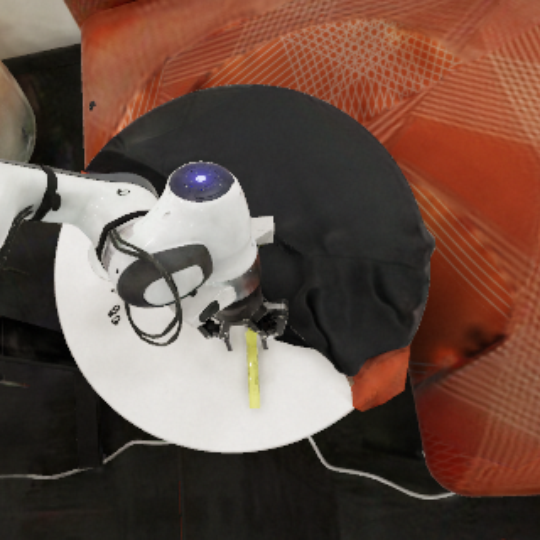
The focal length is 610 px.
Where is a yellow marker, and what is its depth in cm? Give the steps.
Location: (255, 402)
Edge pixels: (251, 347), (254, 408)
Size in the image = √((254 - 251)² + (408 - 347)²) = 61 px
True size ≈ 8.9 cm
Depth = focal length · true size / size in the image = 610 · 8.9 / 61 = 89.0 cm
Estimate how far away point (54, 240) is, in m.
1.862
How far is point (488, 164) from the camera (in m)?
1.175
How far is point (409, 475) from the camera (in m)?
1.485
